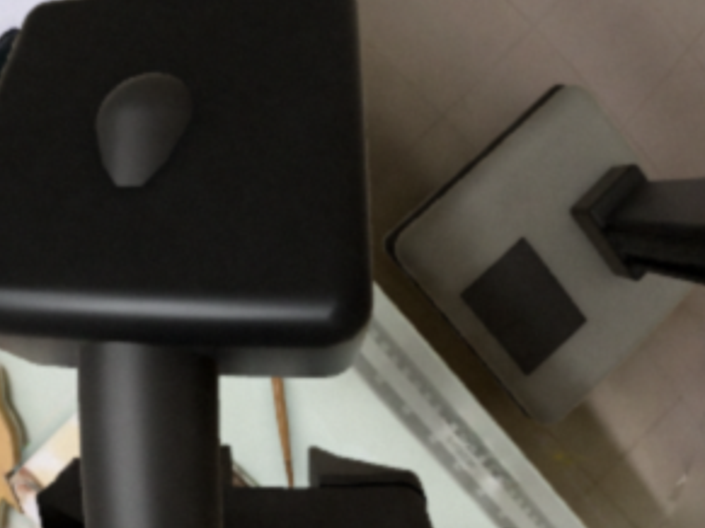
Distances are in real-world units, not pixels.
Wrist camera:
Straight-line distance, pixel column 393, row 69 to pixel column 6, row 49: 895 mm.
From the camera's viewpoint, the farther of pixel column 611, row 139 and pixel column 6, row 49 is pixel column 611, row 139.
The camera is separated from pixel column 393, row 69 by 1051 mm.
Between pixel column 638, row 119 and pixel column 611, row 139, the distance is 284 mm.
